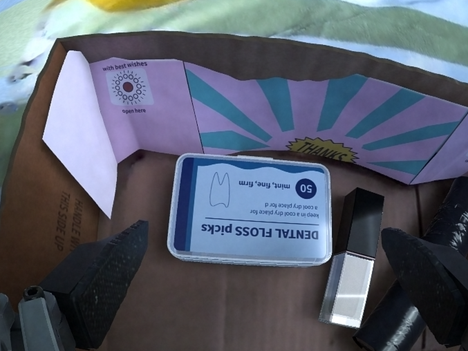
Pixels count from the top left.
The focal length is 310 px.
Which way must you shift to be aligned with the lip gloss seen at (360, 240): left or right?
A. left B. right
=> B. right
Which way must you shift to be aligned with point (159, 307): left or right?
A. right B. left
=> B. left
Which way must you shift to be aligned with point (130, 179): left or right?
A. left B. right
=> A. left
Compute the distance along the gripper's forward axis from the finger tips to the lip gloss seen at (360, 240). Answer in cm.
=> 3.1 centimeters
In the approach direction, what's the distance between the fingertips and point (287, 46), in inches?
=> 0.5 inches
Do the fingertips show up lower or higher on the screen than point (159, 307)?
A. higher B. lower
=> A. higher
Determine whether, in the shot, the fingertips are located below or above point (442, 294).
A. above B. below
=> A. above
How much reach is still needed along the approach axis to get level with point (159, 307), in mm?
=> 14 millimeters
